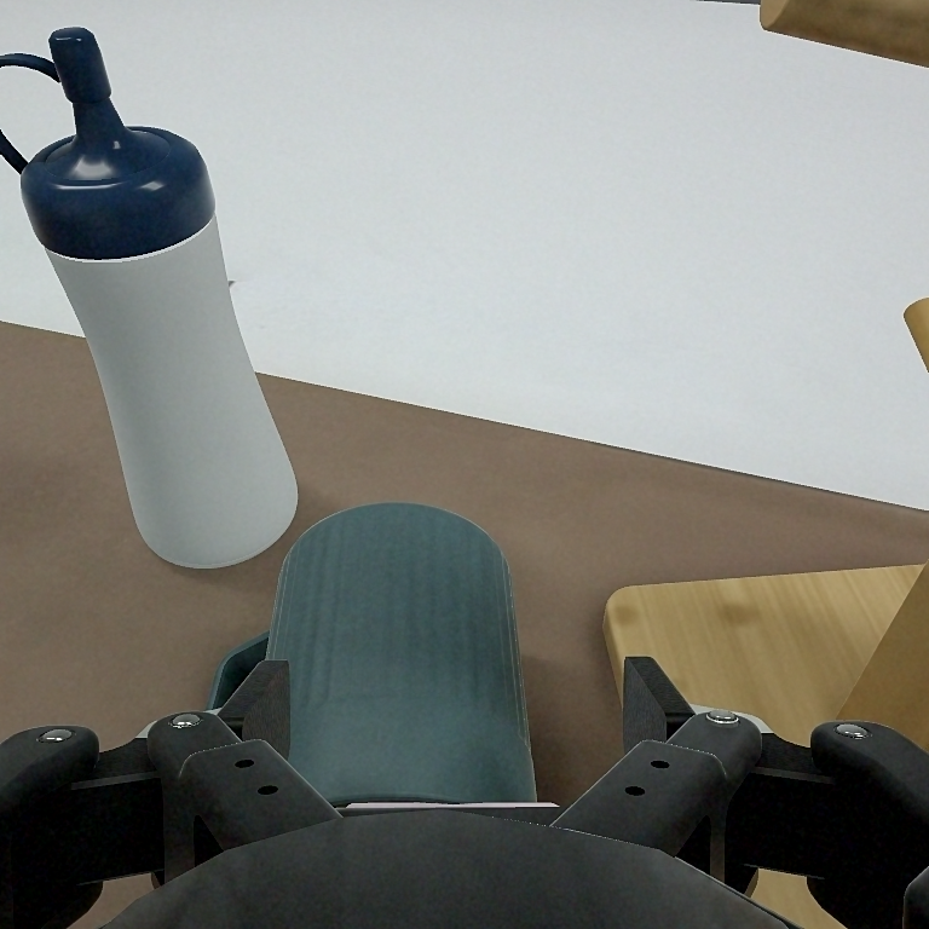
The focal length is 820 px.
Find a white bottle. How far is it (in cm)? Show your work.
Position in the image: (203, 414)
Opposite edges: (110, 415), (253, 371)
Size in pixels = sqrt((253 - 110)**2 + (415 - 371)**2) = 150 px
True size ~ 5.4 cm
Distance from the camera = focal length * true size / size in pixels = 820 * 5.4 / 150 = 29.5 cm
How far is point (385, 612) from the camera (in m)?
0.23
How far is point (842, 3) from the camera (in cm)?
10.7
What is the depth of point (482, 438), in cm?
40.1
